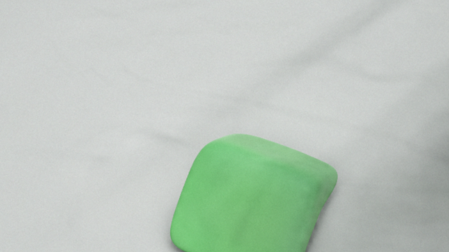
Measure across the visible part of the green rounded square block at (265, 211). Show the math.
Real size ≈ 7.9 cm
Opposite edges: (186, 179), (312, 230)
Apparent size = √((312 - 186)² + (230 - 179)²) = 136 px
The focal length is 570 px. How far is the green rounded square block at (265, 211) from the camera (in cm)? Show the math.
Depth = focal length · real size / apparent size = 570 · 7.9 / 136 = 33.1 cm
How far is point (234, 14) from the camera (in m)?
0.501
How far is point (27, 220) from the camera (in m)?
0.390
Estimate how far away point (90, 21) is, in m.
0.517
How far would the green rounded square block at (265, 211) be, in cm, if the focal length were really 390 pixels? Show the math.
Depth = focal length · real size / apparent size = 390 · 7.9 / 136 = 22.7 cm
